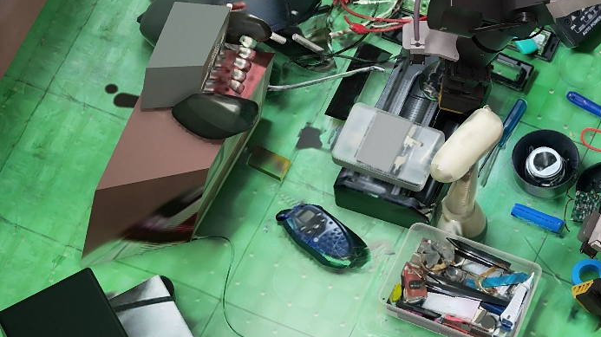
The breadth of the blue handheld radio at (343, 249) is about 0.06 m.
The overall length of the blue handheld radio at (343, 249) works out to 0.14 m.
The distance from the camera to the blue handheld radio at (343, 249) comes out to 4.42 m.
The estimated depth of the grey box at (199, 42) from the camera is 4.37 m.
